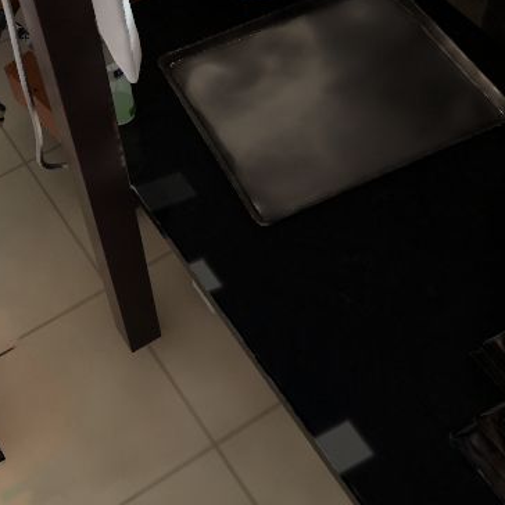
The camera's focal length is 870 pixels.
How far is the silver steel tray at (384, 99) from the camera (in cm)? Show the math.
Actual span ≈ 67.0 cm
Opposite edges: (207, 143), (449, 38)
Span in the image = √((449 − 207)² + (143 − 38)²) = 264 px
Depth = focal length × actual span ÷ span in the image = 870 × 67.0 ÷ 264 = 220.8 cm
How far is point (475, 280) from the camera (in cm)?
178.4
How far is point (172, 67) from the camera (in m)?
2.210
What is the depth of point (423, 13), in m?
2.206
